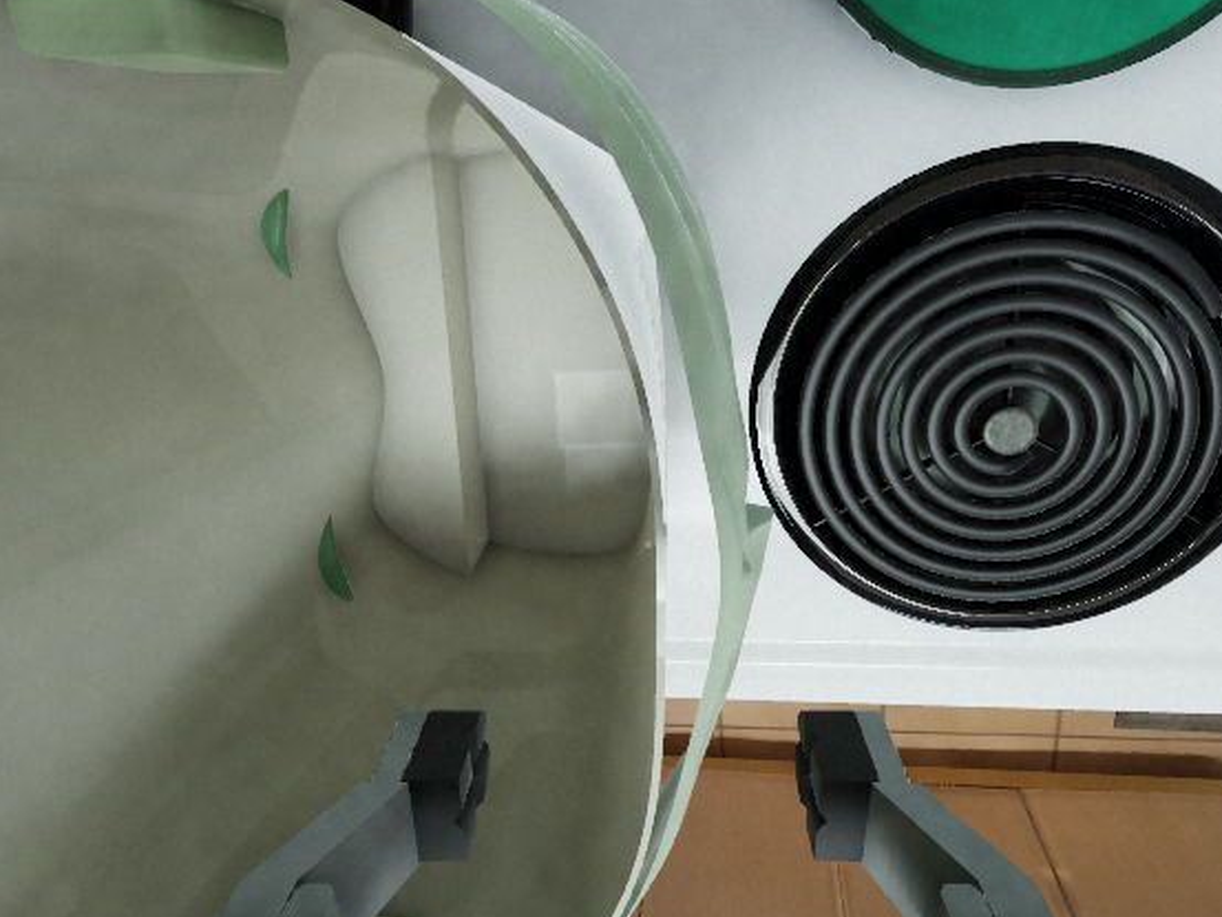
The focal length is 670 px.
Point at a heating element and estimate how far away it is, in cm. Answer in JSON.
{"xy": [1002, 434], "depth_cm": 31.5}
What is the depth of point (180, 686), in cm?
23.7
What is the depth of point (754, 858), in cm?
127.2
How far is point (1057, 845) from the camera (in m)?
1.250
